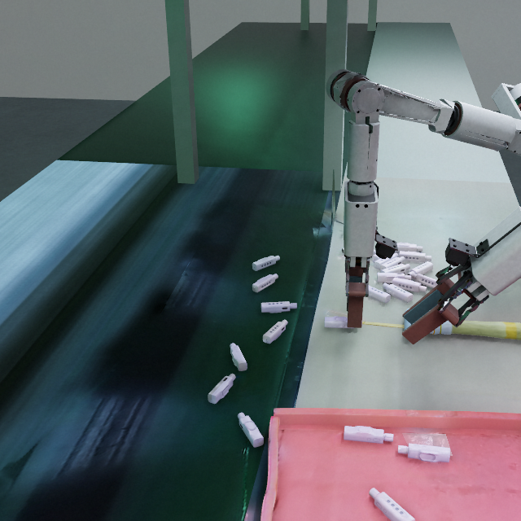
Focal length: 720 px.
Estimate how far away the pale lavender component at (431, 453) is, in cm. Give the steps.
Actual span ≈ 5.6 cm
Opposite edges: (398, 450), (450, 455)
Span in the image = sqrt((450 - 398)^2 + (455 - 450)^2) = 52 px
Distance from the camera = focal length * actual span / span in the image = 720 * 5.6 / 52 = 77.5 cm
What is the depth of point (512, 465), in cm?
79.3
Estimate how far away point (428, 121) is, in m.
0.998
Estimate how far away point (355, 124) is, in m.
0.928
